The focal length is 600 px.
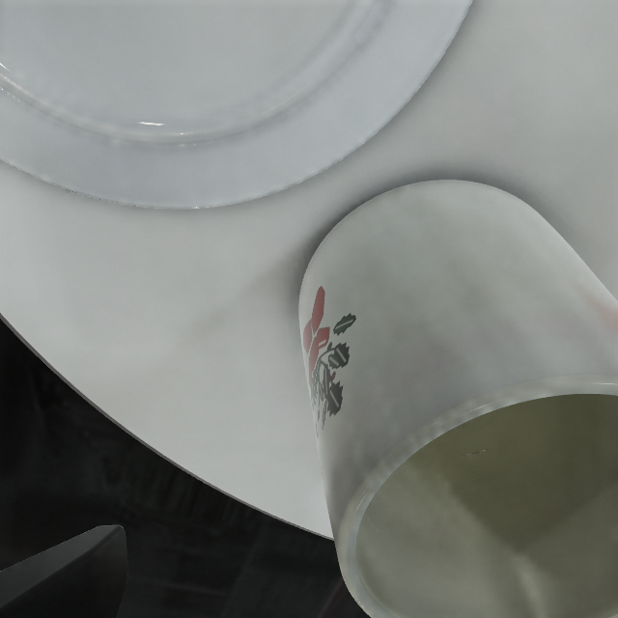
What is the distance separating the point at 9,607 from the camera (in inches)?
2.80

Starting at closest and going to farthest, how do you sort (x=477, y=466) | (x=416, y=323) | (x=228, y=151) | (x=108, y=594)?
(x=108, y=594)
(x=416, y=323)
(x=228, y=151)
(x=477, y=466)

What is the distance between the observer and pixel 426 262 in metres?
0.153

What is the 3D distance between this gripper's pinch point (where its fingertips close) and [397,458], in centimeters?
1.9

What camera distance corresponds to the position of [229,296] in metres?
0.218

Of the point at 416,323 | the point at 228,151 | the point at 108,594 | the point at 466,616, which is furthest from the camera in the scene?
the point at 228,151

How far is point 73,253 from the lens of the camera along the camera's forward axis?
0.678ft

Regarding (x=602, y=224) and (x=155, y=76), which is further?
(x=602, y=224)

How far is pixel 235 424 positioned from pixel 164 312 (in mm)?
59

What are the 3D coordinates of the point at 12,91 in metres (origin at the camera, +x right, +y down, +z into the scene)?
(-0.084, -0.062, 0.171)

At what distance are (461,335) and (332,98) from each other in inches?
3.48

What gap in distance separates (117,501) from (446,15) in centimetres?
126.9

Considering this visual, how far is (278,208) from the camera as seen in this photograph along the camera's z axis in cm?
20.2

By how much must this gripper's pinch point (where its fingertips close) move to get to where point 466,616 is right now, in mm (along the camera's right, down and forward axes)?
(30, 39, 53)

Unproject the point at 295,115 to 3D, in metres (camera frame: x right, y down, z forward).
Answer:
(-0.004, -0.058, 0.179)

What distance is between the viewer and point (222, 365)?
0.233 meters

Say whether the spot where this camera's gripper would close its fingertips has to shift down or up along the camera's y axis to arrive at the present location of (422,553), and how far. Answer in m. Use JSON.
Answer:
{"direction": "down", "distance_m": 0.029}

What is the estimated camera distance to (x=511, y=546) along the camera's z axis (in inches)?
7.01

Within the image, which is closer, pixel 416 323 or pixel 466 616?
pixel 416 323

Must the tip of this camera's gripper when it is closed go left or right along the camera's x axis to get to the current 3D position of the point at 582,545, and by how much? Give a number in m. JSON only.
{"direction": "right", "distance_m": 0.065}

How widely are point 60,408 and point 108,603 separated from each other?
1128 mm

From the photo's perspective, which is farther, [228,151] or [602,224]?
[602,224]

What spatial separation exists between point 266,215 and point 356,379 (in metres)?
0.083

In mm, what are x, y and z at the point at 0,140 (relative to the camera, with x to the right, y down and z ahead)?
(-94, -51, 182)

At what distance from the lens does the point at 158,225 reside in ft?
0.665

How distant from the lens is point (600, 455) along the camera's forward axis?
0.178m
